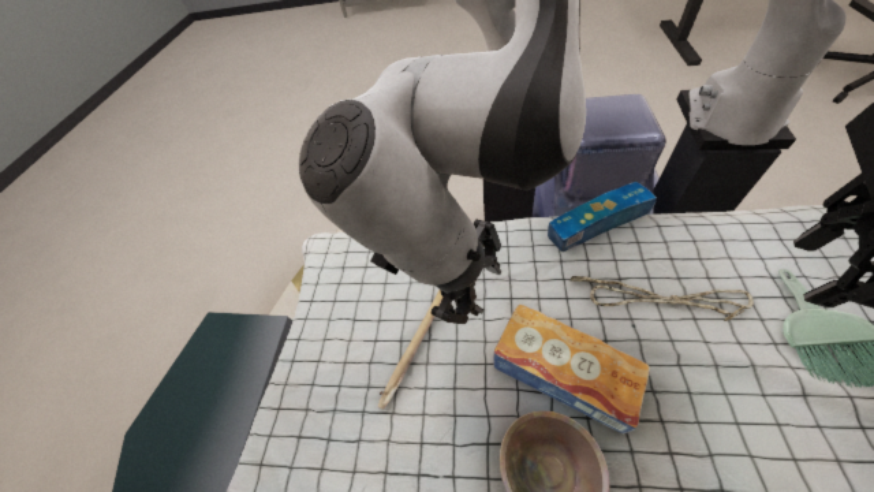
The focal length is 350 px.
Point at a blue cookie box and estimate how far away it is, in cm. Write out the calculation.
Position in the image: (581, 219)
Opposite edges: (549, 238), (651, 192)
Size in the image = √((651 - 549)² + (238 - 192)²) = 112 px
Actual size ≈ 21.2 cm
Distance from the camera = focal length · actual size / size in the image = 350 · 21.2 / 112 = 66.2 cm
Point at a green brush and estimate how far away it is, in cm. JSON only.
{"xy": [809, 327], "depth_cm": 51.4}
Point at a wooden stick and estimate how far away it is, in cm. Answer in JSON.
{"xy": [391, 386], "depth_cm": 54.3}
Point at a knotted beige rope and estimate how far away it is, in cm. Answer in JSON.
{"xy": [675, 298], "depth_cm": 56.7}
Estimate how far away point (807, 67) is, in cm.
62.1
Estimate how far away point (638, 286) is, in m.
0.60
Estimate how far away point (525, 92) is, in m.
0.21
